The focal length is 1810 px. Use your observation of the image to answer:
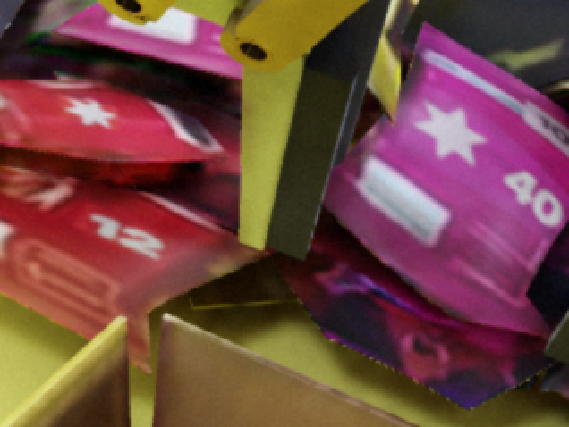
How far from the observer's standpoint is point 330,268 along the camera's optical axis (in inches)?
12.99

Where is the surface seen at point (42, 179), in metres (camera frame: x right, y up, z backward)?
(-0.045, 0.006, -0.336)

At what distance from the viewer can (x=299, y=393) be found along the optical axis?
263 mm

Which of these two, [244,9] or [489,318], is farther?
[489,318]

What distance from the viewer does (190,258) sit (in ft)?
1.059

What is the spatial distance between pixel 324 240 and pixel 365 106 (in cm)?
2.7

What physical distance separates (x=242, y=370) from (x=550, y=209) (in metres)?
0.085

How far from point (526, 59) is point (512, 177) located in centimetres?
4.2

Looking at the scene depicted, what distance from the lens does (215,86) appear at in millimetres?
355

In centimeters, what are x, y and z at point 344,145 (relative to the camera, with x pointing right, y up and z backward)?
(1.0, 1.2, -31.0)

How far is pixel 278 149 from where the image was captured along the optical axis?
280mm

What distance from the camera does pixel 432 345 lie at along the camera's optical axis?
12.65 inches

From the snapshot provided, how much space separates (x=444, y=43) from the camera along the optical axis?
351mm

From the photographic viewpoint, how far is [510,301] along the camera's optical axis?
0.317 metres

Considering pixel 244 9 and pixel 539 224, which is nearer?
pixel 244 9

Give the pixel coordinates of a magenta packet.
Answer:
(505, 165)

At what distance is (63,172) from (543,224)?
0.091m
